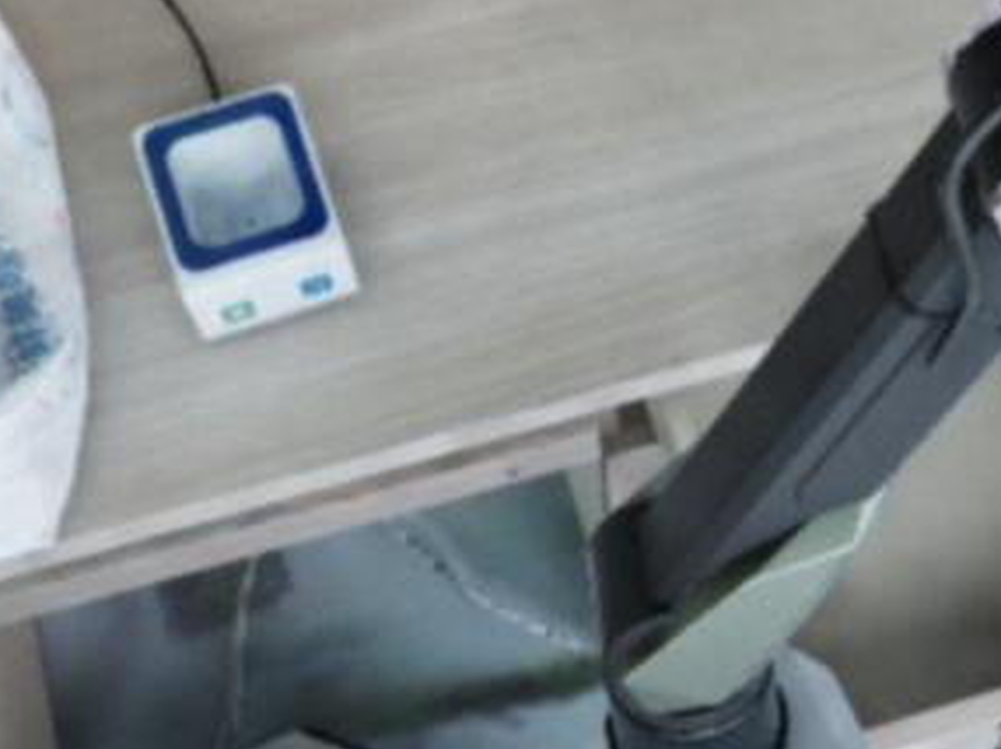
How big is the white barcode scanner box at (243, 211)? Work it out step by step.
True size ~ 12.7 cm
Edge pixels: (208, 105), (279, 318)
Size in the image = sqrt((279 - 208)**2 + (318 - 105)**2) = 225 px
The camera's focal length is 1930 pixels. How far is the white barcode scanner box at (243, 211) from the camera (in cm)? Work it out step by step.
Distance from the camera = focal length * true size / size in the image = 1930 * 12.7 / 225 = 108.9 cm
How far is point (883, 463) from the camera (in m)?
0.744
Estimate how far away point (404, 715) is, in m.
1.759
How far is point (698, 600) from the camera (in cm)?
79.2
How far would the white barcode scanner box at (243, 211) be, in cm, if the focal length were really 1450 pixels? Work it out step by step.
Distance from the camera = focal length * true size / size in the image = 1450 * 12.7 / 225 = 81.8 cm
